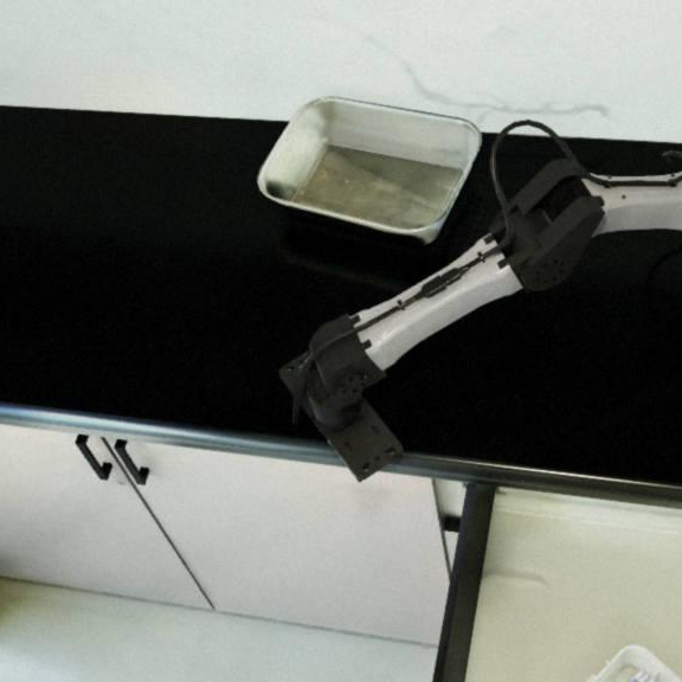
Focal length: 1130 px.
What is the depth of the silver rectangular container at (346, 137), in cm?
166.8
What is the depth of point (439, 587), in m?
1.82
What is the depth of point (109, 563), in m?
2.06
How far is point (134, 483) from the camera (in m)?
1.73
